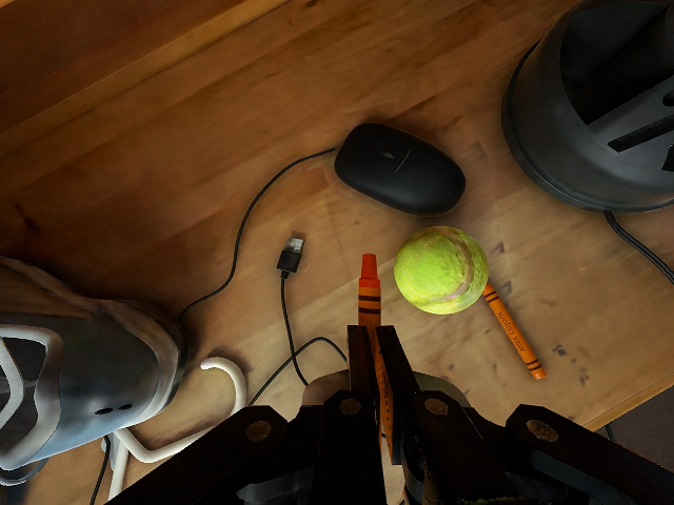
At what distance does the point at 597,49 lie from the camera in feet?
0.68

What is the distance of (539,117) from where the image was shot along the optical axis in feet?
0.69

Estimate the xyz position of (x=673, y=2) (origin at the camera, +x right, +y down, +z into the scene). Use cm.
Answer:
(19.7, -14.7, 16.9)

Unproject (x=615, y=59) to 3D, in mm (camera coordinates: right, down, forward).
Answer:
(194, -135, 200)

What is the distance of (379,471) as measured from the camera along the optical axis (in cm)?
4.8

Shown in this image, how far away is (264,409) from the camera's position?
61 millimetres

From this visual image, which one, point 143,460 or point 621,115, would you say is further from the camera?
point 143,460

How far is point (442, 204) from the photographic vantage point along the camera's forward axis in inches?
8.82

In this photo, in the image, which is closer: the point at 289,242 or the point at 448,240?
the point at 448,240

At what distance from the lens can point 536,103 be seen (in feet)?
0.69

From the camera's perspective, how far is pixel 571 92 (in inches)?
9.22

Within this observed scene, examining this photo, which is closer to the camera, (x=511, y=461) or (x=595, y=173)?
(x=511, y=461)

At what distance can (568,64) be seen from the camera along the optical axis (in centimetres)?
22.8

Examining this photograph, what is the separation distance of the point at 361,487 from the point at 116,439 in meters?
0.28

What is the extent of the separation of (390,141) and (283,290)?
0.15 m

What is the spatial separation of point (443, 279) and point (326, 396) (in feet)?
0.42

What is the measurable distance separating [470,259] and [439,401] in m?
0.13
